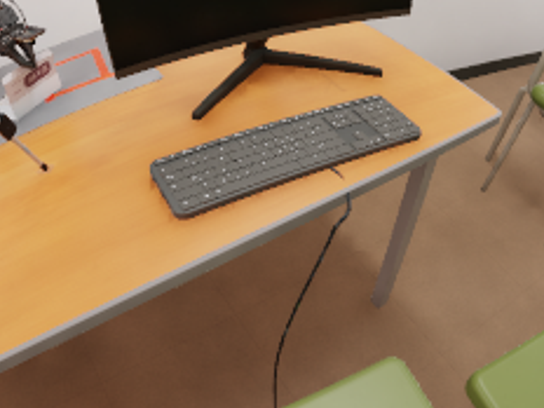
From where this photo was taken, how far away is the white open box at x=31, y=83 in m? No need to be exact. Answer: 0.81
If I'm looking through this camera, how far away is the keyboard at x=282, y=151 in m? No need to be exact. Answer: 0.68
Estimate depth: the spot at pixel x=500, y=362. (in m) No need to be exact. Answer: 0.76
